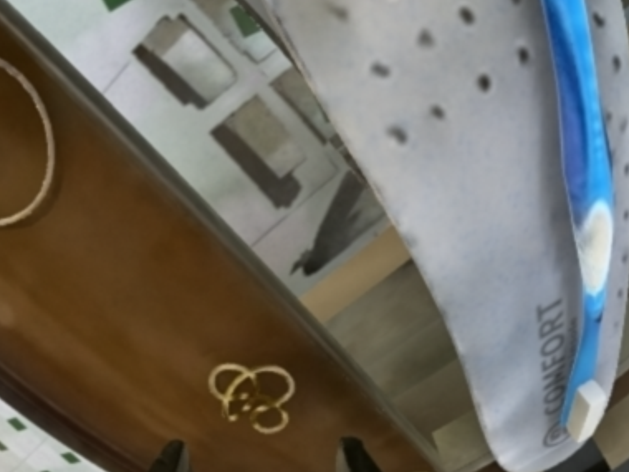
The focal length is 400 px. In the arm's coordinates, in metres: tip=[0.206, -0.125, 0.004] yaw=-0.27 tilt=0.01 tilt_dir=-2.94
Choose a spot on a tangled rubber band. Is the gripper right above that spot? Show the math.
Tangled rubber band: at (262, 429)
Where the gripper would land: (262, 405)
Gap right in the picture ≈ 0.000 m
Gap up in the picture ≈ -0.009 m
Picture right, in the arm's axes = (cos(yaw), sin(yaw)) = (cos(-0.27), sin(-0.27)) = (0.964, -0.267)
Picture up, in the arm's axes = (-sin(yaw), cos(yaw)) = (0.267, 0.964)
Move = gap right × picture right + gap up × picture up = 0.000 × (0.964, -0.267) + (-0.009) × (0.267, 0.964) = (-0.002, -0.009) m
New position = tip + move = (0.206, -0.125) + (-0.002, -0.009) = (0.204, -0.134) m
Length of the move = √((-0.002)² + (-0.009)²) = 0.009 m
Lined up (within 0.02 m)? 0.009 < 0.02, so yes
